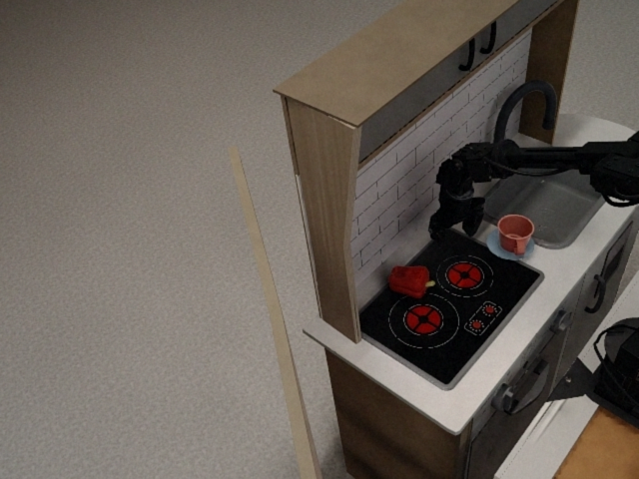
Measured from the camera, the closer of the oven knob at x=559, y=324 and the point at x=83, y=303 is the oven knob at x=559, y=324.
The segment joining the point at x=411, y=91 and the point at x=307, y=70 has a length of 15.0 centimeters.
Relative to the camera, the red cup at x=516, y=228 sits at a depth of 108.8 centimeters.
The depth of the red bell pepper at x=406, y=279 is 100.9 centimeters.
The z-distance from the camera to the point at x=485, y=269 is 105.7 centimeters.
